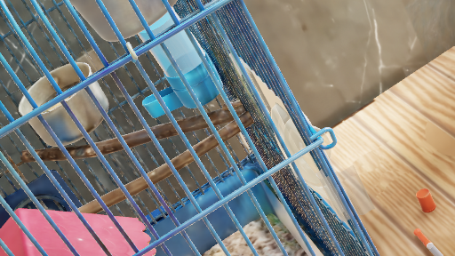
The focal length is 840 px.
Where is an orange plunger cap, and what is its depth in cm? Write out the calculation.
Location: (424, 197)
Edges: (420, 190), (430, 211)
Apparent size = √((430 − 420)² + (211 − 190)²) = 23 px
Actual size ≈ 2.8 cm
Depth = focal length × actual size / apparent size = 840 × 2.8 / 23 = 102.3 cm
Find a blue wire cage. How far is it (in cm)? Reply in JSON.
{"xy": [309, 193], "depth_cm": 48.8}
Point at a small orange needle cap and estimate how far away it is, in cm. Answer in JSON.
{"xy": [417, 232], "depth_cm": 95.4}
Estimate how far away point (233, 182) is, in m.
1.068
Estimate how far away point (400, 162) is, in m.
1.079
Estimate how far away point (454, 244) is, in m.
0.924
